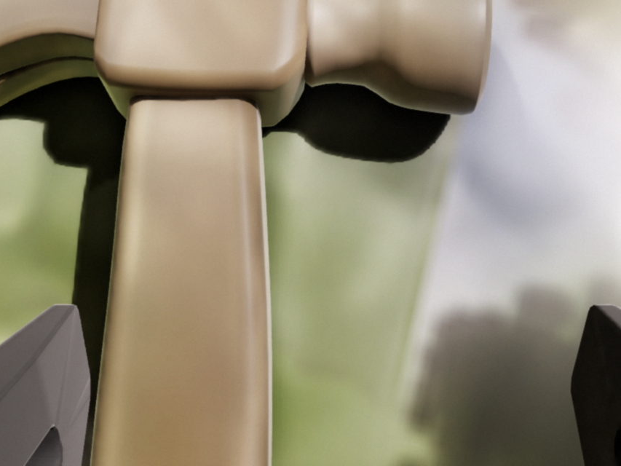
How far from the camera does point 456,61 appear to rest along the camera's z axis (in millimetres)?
157

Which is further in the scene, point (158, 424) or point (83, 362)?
point (158, 424)

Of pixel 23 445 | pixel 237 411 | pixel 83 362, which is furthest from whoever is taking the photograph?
pixel 237 411

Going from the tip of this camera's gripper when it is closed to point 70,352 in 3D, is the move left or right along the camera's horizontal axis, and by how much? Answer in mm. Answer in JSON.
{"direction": "left", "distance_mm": 30}

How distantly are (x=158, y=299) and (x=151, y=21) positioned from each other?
50 mm

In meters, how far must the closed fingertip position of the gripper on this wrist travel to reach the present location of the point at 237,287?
0.045

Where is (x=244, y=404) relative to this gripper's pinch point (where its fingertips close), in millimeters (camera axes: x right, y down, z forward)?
(-14, 15, 39)

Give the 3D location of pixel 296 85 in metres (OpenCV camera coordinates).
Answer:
(-0.003, -0.028, 0.168)

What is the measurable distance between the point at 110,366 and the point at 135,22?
2.42 inches

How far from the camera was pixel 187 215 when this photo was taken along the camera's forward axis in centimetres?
15.5

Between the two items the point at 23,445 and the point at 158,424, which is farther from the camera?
the point at 158,424

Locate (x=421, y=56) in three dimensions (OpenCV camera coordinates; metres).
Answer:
(0.020, -0.032, 0.158)

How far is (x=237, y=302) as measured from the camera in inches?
5.95

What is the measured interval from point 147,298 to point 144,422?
0.021m

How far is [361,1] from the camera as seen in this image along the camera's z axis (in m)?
0.161

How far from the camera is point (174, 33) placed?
0.515 feet

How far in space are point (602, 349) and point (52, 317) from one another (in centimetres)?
6.3

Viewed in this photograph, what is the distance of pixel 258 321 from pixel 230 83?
0.042 meters

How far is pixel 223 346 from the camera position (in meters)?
0.150

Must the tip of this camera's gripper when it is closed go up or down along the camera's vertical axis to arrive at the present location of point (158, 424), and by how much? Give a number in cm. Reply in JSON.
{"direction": "down", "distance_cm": 1.9}

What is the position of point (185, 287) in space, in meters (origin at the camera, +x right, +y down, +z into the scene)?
(-0.022, 0.010, 0.153)

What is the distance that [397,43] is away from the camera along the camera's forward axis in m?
0.158

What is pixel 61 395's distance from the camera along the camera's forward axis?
97 mm

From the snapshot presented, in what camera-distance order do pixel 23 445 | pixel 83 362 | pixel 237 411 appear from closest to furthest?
pixel 23 445, pixel 83 362, pixel 237 411

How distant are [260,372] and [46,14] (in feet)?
0.248

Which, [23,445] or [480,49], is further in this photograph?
[480,49]

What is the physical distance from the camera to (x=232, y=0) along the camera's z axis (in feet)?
0.519
